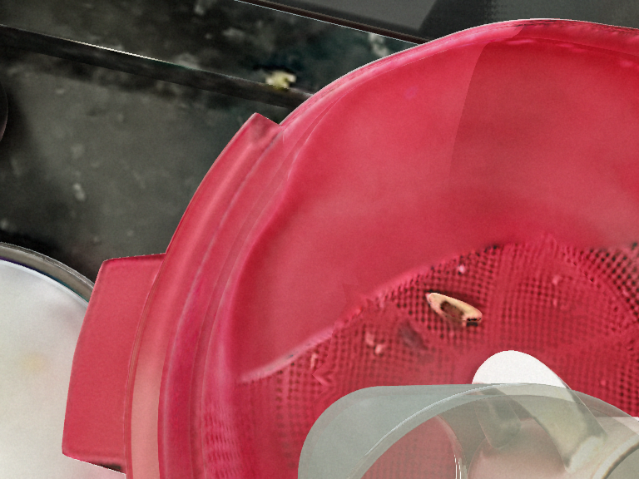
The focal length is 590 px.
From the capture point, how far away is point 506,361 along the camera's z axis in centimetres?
18.3

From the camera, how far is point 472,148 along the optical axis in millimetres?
250

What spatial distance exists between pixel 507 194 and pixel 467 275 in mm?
42

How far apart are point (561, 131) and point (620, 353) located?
103 mm

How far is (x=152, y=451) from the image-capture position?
5.63 inches

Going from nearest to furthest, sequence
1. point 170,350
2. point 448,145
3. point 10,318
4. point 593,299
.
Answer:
1. point 170,350
2. point 10,318
3. point 448,145
4. point 593,299

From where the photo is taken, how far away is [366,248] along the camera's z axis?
0.26m

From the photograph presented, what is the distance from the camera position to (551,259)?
0.27m

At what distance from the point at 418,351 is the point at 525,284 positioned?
0.06 metres

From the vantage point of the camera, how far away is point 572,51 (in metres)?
0.21

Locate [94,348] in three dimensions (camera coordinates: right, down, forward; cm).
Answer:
(-5.6, 2.7, 14.8)

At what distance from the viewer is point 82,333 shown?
0.15 m

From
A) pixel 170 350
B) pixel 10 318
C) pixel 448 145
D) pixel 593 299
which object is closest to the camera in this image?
pixel 170 350

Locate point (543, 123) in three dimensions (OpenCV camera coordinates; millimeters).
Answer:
(90, -47, 240)

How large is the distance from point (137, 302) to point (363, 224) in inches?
4.90

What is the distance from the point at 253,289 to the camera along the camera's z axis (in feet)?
0.77

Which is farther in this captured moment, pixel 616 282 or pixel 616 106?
pixel 616 282

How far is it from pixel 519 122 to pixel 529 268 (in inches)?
2.62

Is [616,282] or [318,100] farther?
[616,282]

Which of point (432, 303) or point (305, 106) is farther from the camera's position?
point (432, 303)

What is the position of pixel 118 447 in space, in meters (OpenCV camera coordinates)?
(-0.049, 0.050, 0.144)

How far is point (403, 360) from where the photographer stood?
0.25m

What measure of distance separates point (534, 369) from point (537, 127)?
0.360 ft
